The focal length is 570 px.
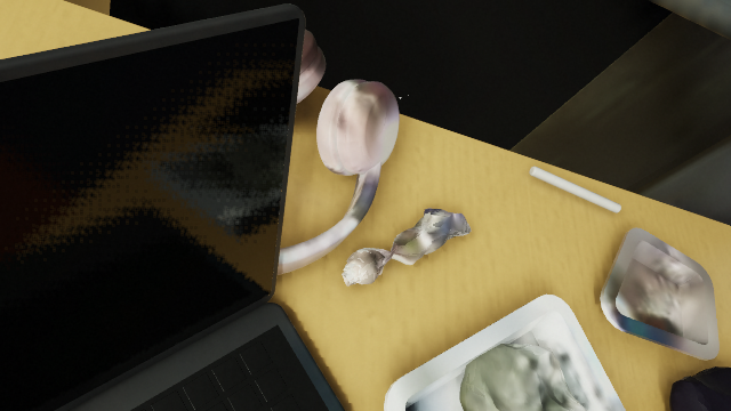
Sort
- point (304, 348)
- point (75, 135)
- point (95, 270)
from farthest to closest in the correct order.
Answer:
1. point (304, 348)
2. point (95, 270)
3. point (75, 135)

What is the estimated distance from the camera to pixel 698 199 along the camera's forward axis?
0.884 metres

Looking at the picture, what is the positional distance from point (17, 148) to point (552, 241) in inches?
17.62

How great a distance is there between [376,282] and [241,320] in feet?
0.369

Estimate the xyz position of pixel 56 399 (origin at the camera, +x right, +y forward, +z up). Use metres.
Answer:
(-0.157, 0.287, -0.098)

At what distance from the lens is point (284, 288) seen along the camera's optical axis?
397 millimetres

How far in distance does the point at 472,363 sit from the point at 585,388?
0.106 meters

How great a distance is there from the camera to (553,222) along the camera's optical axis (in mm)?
539

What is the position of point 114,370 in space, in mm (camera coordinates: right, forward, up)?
(-135, 306, -89)

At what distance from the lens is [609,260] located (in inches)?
21.54

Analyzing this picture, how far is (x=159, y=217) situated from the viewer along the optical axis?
0.839 ft

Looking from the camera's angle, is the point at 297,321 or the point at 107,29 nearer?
the point at 297,321

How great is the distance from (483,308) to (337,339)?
0.434ft

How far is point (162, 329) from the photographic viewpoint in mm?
312

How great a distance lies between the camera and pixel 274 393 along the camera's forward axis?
348 millimetres

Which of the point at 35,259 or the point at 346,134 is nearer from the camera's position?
the point at 35,259

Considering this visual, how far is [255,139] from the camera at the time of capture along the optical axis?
0.267 m
